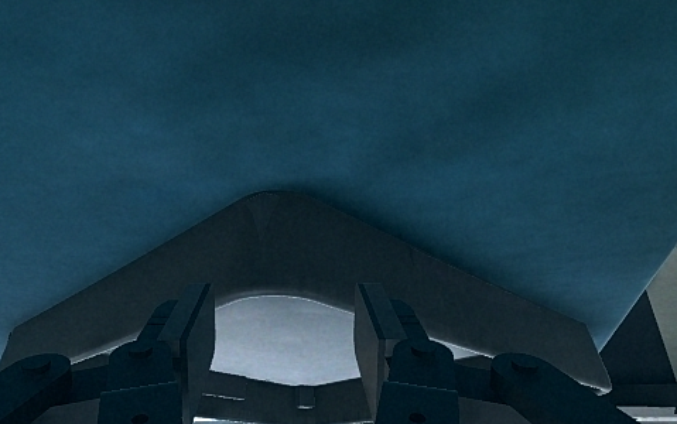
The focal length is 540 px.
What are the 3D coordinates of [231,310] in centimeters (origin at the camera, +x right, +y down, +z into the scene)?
(-6.1, 5.5, 30.2)

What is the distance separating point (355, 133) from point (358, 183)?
29 millimetres

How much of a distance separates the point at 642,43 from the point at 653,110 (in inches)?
1.24

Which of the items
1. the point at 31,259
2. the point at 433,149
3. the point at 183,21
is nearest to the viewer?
the point at 183,21

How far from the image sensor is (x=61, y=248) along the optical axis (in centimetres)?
22.8

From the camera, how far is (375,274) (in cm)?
20.3

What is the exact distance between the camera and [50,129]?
0.153m

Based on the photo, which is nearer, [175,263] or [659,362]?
[175,263]

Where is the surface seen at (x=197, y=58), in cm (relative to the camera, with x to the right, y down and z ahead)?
(-3.5, -3.8, 13.0)

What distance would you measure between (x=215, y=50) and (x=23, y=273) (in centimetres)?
19.1

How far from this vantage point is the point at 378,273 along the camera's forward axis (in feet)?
0.673

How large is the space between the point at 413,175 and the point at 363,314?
0.062 metres

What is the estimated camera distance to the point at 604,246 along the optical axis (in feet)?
0.798

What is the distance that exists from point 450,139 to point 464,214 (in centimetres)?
5.3

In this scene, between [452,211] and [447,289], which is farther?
[447,289]

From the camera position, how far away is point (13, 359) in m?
0.306

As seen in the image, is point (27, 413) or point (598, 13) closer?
point (27, 413)

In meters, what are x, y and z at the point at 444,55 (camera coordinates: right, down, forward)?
(0.026, -0.039, 0.134)

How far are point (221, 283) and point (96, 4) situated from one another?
0.096 meters

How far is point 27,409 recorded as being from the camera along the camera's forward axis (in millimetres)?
90

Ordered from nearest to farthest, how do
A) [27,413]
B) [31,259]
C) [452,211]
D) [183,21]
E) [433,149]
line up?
1. [27,413]
2. [183,21]
3. [433,149]
4. [452,211]
5. [31,259]

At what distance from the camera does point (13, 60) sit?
127 millimetres

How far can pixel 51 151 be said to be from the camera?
0.163m
